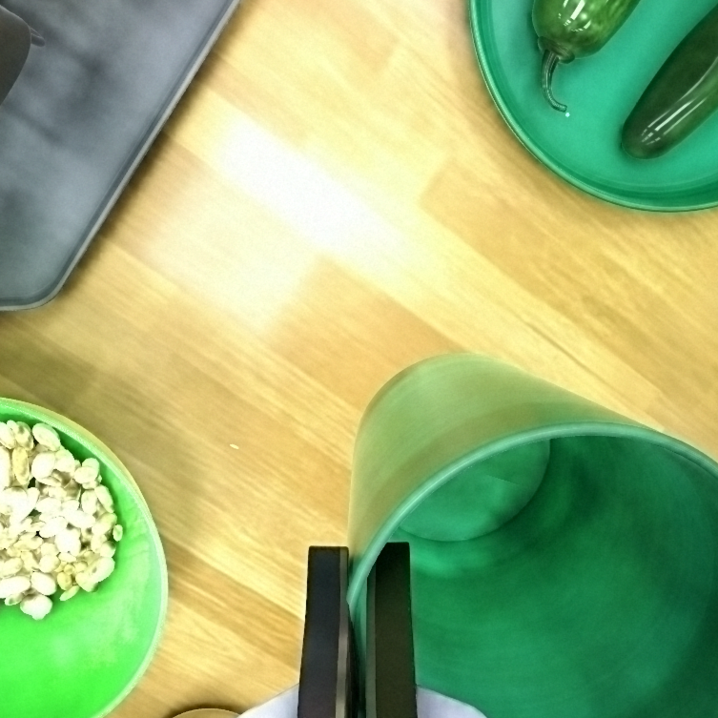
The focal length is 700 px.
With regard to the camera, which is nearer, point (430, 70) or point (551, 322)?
point (430, 70)

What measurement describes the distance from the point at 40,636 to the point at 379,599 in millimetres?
283

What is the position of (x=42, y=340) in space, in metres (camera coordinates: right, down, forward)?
(-0.145, -0.008, 0.320)

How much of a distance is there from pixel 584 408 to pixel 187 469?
0.257 meters

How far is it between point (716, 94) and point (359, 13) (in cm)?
15.3

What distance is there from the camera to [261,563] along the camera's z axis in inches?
13.94

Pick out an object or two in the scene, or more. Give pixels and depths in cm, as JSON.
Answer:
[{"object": "dark green vegetable", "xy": [683, 86], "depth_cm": 29.2}, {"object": "peanuts", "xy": [12, 531], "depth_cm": 31.5}, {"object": "green chilli pepper", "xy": [564, 22], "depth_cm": 27.1}]

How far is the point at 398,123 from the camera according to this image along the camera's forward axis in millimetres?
309

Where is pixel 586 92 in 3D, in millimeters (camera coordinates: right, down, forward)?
(101, -118, 309)

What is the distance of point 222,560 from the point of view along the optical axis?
1.156 ft

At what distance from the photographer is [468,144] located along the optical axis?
0.314m

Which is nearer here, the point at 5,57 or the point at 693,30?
the point at 5,57

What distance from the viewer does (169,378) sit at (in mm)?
329

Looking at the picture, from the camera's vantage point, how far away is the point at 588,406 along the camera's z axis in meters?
0.121

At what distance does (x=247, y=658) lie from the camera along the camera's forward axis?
1.201ft

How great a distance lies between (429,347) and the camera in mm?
334

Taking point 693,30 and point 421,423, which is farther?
point 693,30

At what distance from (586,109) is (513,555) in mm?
213
